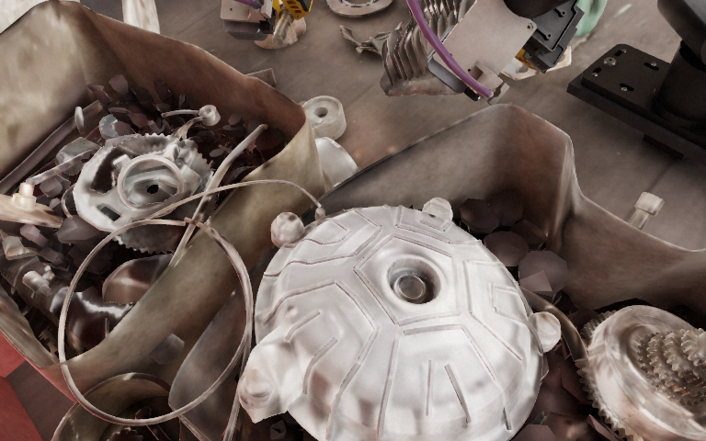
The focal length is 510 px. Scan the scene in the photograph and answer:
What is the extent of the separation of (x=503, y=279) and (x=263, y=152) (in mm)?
227

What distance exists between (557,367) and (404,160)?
0.187 meters

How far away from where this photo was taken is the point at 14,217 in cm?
37.2

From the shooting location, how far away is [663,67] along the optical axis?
0.508 m

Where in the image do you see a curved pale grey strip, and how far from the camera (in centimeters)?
(224, 166), 37.6 centimeters

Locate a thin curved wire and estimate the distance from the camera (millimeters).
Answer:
[227, 243], 326 millimeters

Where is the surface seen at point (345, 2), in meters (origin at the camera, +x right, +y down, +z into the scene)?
(-0.011, -0.311, 0.723)

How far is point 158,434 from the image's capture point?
34.0 cm

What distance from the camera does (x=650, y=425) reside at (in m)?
0.316

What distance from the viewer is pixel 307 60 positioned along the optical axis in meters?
0.677

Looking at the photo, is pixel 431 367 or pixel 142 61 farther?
pixel 142 61

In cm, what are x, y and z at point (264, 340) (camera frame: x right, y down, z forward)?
(-5.1, 6.8, 28.9)

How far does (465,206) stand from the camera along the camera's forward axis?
0.420 meters

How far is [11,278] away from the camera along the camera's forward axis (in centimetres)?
48.4

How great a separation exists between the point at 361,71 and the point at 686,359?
0.475 meters

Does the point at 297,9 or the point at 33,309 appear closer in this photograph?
the point at 33,309

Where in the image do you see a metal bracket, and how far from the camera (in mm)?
[23, 199], 388 mm

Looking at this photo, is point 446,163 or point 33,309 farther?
point 33,309

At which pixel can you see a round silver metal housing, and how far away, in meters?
[419,289], 0.307 meters

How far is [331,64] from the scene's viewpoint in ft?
2.180

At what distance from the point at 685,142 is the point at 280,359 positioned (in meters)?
0.418
